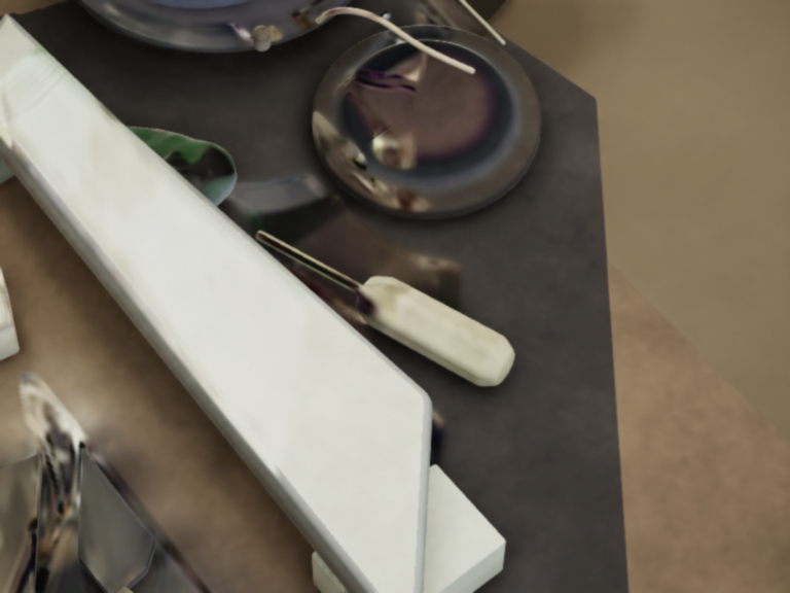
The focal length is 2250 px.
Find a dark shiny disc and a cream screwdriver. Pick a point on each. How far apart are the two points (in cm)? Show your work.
Dark shiny disc: pixel (391, 133), depth ≈ 112.4 cm
Cream screwdriver: pixel (432, 341), depth ≈ 106.7 cm
Gap in the image plane ≈ 10.4 cm
Depth gap = 112.4 − 106.7 = 5.7 cm
Total distance = √(gap in the image plane² + depth gap²) = √(10.4² + 5.7²) = 11.9 cm
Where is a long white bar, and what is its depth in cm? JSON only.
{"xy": [350, 506], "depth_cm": 98.1}
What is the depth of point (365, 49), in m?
1.16
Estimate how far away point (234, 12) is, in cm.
114.8
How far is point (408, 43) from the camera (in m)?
1.15
